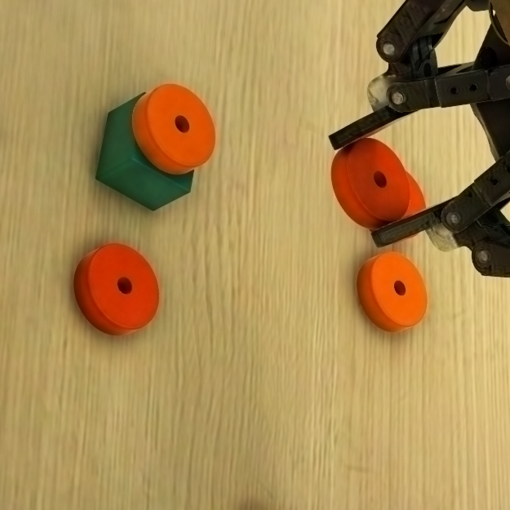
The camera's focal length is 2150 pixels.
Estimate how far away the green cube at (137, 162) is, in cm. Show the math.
Actual size ≈ 4.5 cm
Opposite edges: (107, 115), (164, 205)
Size in pixels = √((164 − 107)² + (205 − 115)²) = 107 px
Distance = focal length × actual size / size in pixels = 2150 × 4.5 / 107 = 90.4 cm
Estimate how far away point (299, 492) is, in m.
0.91
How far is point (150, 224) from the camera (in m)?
0.90
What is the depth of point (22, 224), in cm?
84.6
